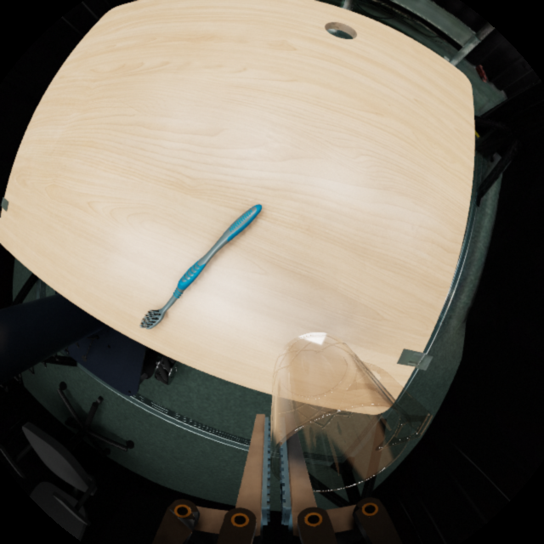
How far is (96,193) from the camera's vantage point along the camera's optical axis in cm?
21.7

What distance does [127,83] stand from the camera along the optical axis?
0.198 metres

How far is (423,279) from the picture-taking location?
0.228 meters

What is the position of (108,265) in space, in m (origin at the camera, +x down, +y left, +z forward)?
(-0.008, 0.198, 0.227)

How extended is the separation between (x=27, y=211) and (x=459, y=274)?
1456mm

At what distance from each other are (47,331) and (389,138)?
750 millimetres

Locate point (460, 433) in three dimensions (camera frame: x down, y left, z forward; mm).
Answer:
(914, -1068, 738)

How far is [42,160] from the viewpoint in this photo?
207mm

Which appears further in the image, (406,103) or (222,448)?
(222,448)

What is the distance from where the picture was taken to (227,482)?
3.356 feet

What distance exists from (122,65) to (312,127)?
1.059 ft

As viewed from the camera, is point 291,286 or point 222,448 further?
point 222,448

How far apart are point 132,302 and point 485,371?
1.459 meters

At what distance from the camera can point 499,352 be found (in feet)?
2.162

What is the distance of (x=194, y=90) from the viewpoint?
0.204 m

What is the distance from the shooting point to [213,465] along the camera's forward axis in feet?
3.277

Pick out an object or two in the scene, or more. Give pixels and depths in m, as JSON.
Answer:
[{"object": "transparent mug", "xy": [319, 389], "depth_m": 0.100}]
